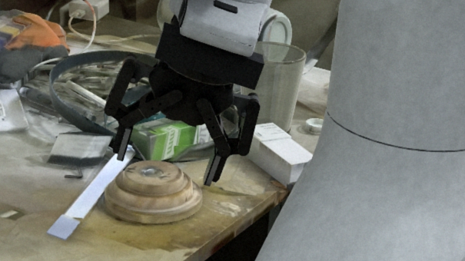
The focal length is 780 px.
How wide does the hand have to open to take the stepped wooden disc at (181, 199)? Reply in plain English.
Close to 96 mm.
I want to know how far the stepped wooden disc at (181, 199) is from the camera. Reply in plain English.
Depth: 749 mm.
